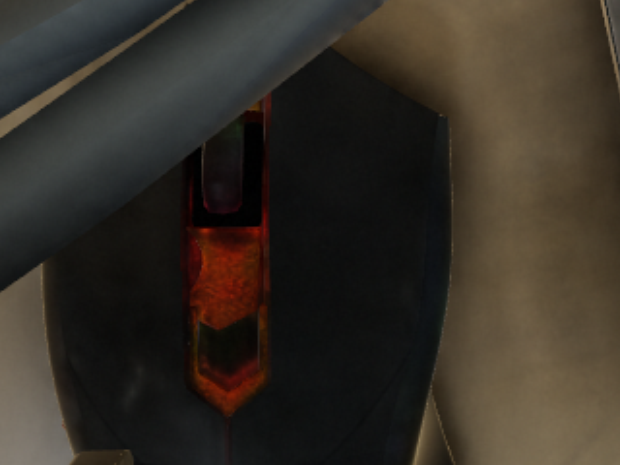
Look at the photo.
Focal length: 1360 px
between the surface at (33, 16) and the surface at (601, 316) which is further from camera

Farther: the surface at (601, 316)

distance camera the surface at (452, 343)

245 mm from the camera.

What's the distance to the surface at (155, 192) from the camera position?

The camera is 218 mm from the surface at (155, 192).

